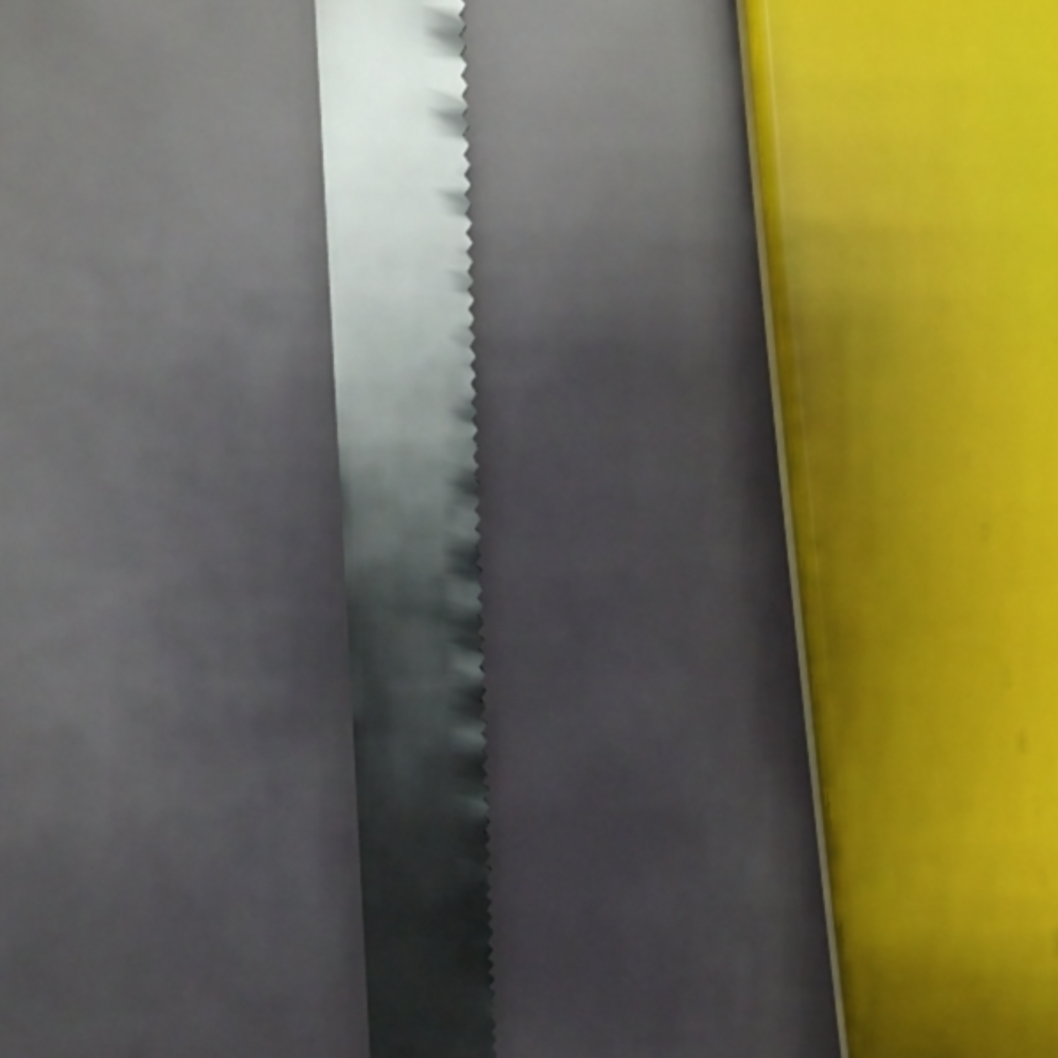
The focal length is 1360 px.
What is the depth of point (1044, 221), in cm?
10.3
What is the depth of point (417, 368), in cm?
11.2
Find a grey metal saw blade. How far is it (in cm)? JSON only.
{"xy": [415, 698], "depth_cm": 11.8}
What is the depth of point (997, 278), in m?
0.10
